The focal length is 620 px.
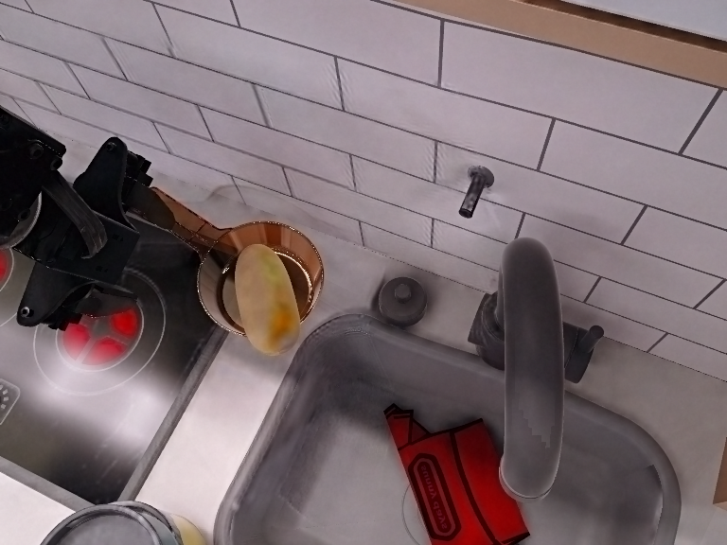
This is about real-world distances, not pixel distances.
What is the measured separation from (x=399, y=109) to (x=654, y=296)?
17.3 centimetres

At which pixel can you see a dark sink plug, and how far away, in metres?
(402,299), 0.401 metres

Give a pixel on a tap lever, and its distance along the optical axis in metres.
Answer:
[594,333], 0.333 metres

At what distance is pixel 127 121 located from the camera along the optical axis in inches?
16.96

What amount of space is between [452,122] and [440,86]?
22 mm

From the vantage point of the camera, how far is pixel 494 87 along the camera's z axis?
0.254m

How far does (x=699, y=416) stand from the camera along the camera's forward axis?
379mm

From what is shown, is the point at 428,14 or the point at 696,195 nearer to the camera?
the point at 428,14

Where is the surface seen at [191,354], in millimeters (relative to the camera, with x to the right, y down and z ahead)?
(-114, 54, 415)

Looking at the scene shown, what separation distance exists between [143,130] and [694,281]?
0.354 metres

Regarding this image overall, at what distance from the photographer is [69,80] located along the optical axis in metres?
0.414

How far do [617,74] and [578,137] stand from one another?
3.9cm

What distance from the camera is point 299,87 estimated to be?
0.311m

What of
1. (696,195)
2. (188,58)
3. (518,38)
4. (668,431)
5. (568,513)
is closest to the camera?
(518,38)

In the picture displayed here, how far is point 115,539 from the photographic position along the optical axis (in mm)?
299

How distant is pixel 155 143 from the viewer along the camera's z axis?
17.40 inches

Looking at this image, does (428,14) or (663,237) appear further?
(663,237)

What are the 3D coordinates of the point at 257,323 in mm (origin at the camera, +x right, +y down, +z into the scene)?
(-63, 30, 370)

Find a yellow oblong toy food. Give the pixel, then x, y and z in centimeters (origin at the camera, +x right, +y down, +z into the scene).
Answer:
(279,331), at (-4.9, 3.5, 36.6)

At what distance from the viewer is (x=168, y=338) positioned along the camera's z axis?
42.1 centimetres
